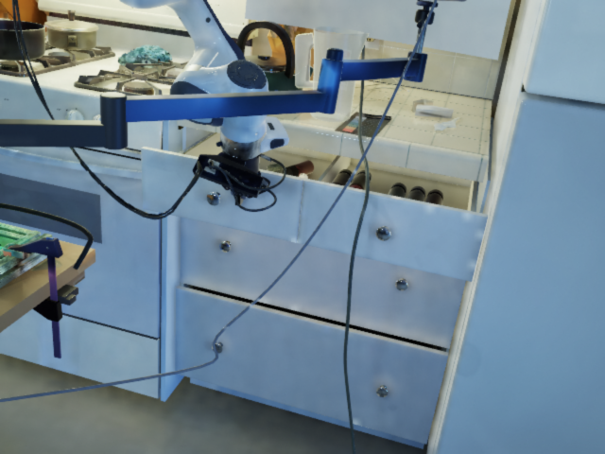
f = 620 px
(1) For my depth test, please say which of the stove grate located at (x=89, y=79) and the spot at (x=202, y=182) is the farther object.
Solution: The stove grate located at (x=89, y=79).
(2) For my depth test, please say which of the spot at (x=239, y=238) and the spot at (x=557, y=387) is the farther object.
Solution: The spot at (x=239, y=238).
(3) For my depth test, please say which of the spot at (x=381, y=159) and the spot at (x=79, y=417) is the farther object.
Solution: The spot at (x=79, y=417).
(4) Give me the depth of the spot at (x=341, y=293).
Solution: 1.62m.
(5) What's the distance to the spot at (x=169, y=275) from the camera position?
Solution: 1.69m.
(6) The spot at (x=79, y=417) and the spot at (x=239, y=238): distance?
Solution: 0.75m.
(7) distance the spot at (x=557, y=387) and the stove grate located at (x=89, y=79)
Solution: 1.34m.
